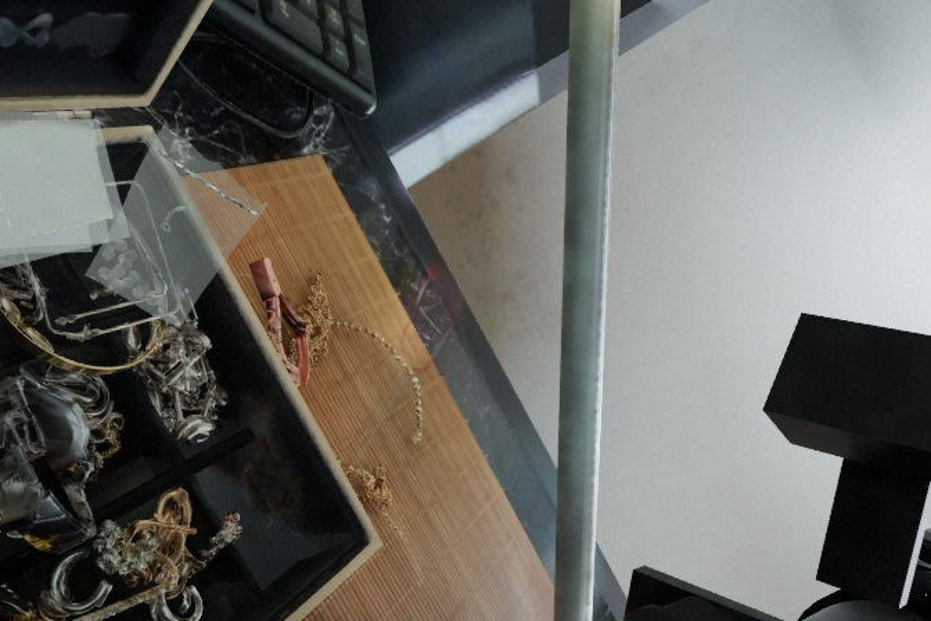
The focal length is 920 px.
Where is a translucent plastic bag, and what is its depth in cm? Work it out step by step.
Location: (17, 212)
Edges: (10, 112), (29, 261)
Span in the image = sqrt((29 - 10)^2 + (261 - 112)^2) = 150 px
True span: about 4.5 cm
Depth = focal length * true span / span in the image = 920 * 4.5 / 150 = 27.6 cm
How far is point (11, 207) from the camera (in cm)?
27.1
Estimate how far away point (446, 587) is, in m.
0.452
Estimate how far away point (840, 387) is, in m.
0.194
